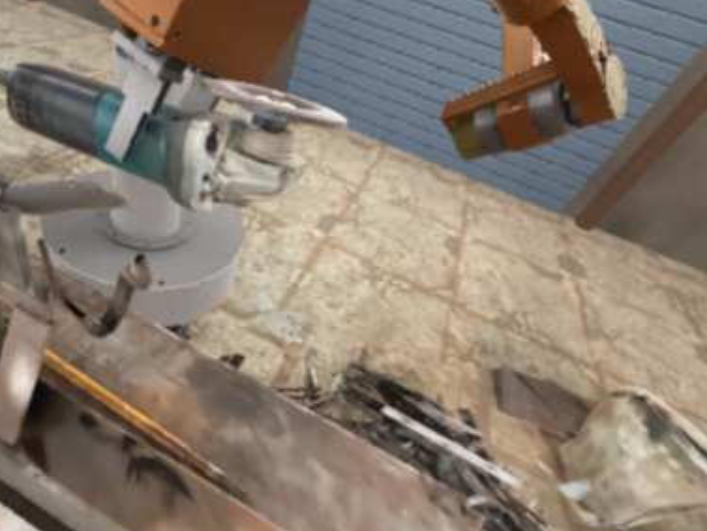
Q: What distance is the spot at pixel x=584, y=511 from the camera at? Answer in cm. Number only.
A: 133.6
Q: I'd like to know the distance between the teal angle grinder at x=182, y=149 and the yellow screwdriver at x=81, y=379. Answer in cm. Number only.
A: 19.4
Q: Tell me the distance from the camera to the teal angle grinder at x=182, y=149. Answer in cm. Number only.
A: 25.7
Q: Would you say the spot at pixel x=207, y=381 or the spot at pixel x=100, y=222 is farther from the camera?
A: spot at pixel x=100, y=222
